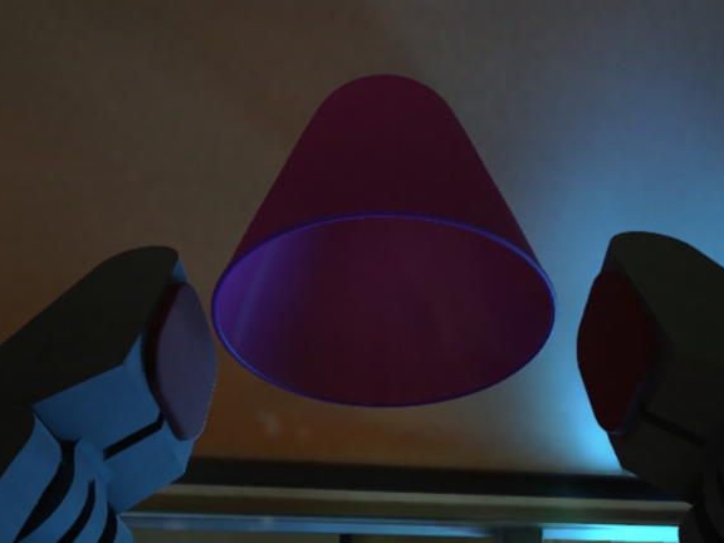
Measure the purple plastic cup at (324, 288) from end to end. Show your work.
True size ≈ 7.5 cm
Edges: (225, 346), (498, 189)
Size in the image = √((498 - 225)² + (346 - 189)²) = 315 px
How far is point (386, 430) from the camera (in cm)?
37.2
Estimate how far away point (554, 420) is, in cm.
35.3
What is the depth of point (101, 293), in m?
0.086
